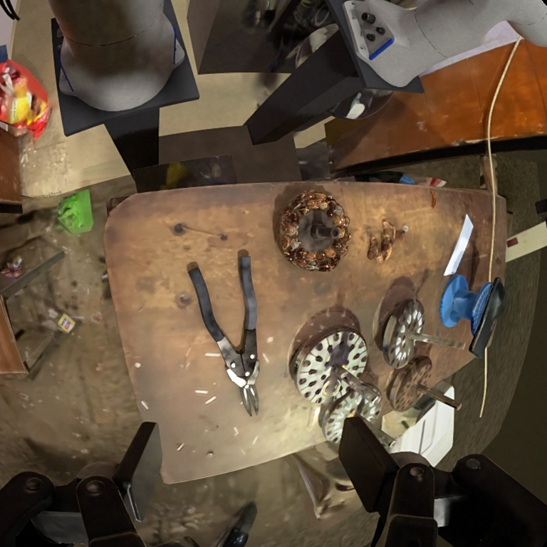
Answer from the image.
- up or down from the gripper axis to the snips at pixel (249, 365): down
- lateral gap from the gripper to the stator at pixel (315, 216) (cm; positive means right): 11.4
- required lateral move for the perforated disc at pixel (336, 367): right
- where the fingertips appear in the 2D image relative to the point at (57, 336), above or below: below
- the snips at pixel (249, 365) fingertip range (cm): 32.8
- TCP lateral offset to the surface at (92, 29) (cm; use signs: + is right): -13.0
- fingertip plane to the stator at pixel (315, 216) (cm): 30.1
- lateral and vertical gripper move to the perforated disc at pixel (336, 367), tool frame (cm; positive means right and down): (16.4, 10.6)
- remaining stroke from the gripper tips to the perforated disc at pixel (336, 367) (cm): 32.4
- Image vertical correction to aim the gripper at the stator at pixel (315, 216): up
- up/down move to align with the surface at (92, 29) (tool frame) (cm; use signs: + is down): -27.6
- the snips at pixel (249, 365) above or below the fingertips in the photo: above
